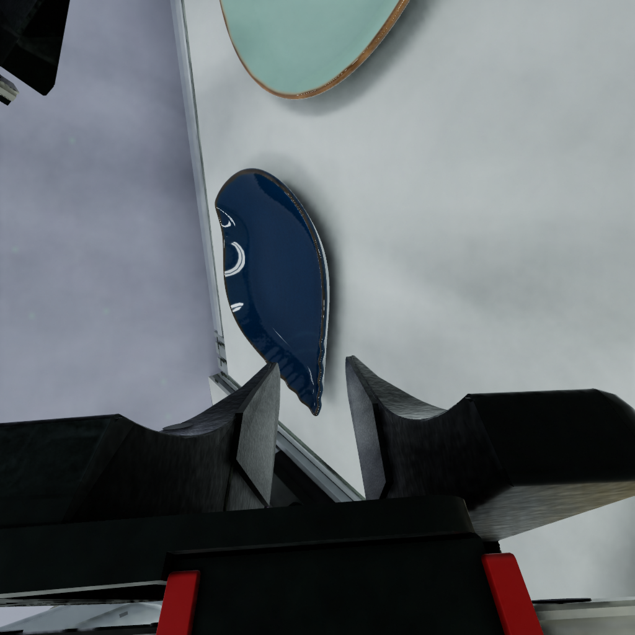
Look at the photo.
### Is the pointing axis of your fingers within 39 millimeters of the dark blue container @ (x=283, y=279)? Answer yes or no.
No.

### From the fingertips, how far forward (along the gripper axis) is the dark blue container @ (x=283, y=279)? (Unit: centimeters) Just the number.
13.6

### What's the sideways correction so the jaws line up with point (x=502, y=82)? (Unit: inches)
right: 3.5

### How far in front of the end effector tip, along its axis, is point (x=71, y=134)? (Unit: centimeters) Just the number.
28.7

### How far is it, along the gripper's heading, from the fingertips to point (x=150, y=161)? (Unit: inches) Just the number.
12.7

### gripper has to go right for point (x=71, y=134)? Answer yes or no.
No.

